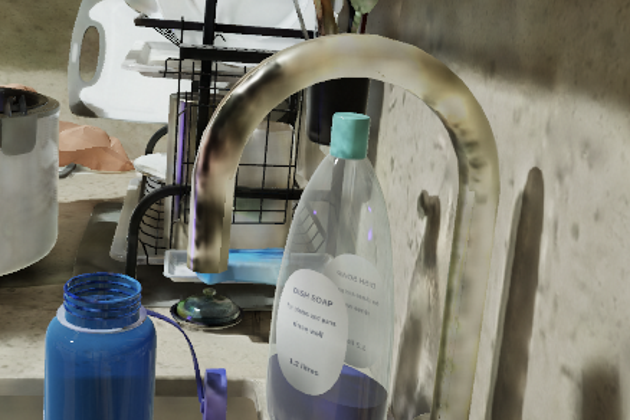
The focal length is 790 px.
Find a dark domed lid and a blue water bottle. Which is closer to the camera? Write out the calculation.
Dark domed lid: at (184, 311), depth: about 88.5 cm
Blue water bottle: at (107, 314), depth: about 62.2 cm
Compare the depths: 62.2 < 88.5
Closer to the camera: blue water bottle
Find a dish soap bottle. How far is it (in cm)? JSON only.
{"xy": [353, 338], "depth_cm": 62.0}
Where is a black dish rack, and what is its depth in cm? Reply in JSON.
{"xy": [137, 226], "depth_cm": 90.4}
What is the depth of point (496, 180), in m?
0.474
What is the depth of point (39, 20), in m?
1.581
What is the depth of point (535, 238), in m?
0.478
